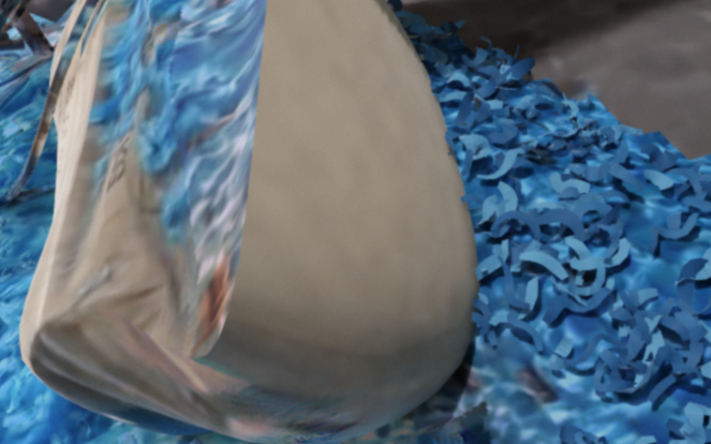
depth of the spot at pixel x=30, y=314
Answer in metres.
Around 0.505 m
Tell me how far into the scene the spot at pixel x=364, y=419 sits, measured from the camera. Answer in metres.
Around 0.506 m
Straight-line distance, the spot at pixel x=707, y=368 to the spot at pixel x=336, y=350, in metres?
Around 0.224 m
depth from camera for the spot at pixel x=130, y=217
Answer in metres.
Around 0.506 m
I need to know: is the spot at pixel x=336, y=350 over 0.9 m from the camera? (yes/no)
No
Compute the depth of the spot at pixel x=707, y=368 in camera coordinates. Answer in metres.
Around 0.540 m
The spot at pixel x=167, y=131 from the spot at pixel x=30, y=314, distance, in metres?
Around 0.122 m
How far is it from the spot at pixel x=130, y=217 over to the spot at pixel x=175, y=93, in metres?
Around 0.074 m
